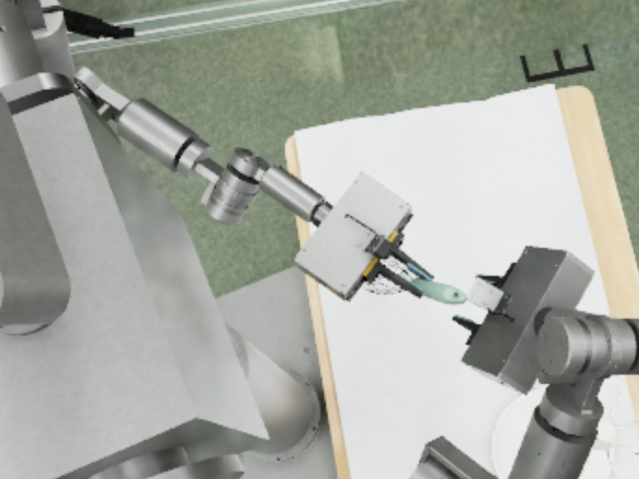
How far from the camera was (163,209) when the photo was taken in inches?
33.68

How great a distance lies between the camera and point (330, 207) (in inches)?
43.00

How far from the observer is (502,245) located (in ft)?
4.721

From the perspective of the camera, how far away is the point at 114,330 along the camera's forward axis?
62.6 cm

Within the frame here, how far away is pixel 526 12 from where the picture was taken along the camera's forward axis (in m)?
2.284

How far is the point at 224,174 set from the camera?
1126mm

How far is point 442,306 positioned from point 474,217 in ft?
0.586

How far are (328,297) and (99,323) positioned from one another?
0.841m

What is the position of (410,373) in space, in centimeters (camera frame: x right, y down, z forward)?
(16.1, 23.5, 139.0)

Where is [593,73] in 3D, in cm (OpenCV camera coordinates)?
(76.7, -46.6, 220.4)

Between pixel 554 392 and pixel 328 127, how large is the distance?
36.79 inches

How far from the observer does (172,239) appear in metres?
0.831

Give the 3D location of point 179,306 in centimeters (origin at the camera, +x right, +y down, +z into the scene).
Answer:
(-11.7, 5.9, 71.9)

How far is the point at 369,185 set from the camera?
42.86 inches

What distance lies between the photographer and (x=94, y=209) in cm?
65.8
